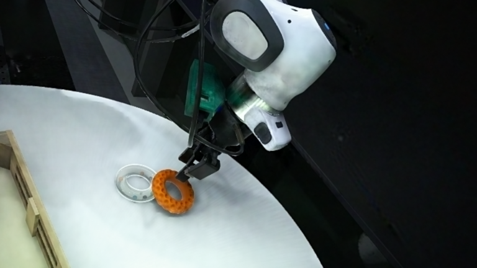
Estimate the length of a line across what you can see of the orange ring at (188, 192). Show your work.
Actual size ≈ 8.8 cm
Opposite edges: (154, 176), (191, 206)
Size in pixels = √((191 - 154)² + (206 - 176)²) = 48 px
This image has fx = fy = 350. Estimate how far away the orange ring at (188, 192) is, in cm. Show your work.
Depth = focal length × actual size / size in pixels = 350 × 8.8 / 48 = 64.2 cm
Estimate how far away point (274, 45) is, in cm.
47.3
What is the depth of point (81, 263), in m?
0.499
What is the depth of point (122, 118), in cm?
77.6
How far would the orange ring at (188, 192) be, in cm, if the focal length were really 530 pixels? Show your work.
Depth = focal length × actual size / size in pixels = 530 × 8.8 / 48 = 97.2 cm
